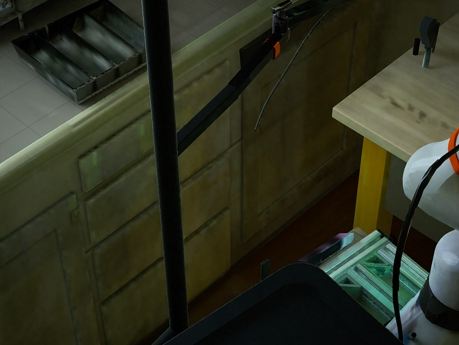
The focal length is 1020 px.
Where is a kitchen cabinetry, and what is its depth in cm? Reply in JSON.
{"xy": [142, 130], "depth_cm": 221.1}
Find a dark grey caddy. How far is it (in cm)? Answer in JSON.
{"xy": [98, 58], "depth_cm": 212.5}
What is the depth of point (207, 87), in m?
2.31
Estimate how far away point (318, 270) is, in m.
1.57
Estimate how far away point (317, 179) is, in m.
2.97
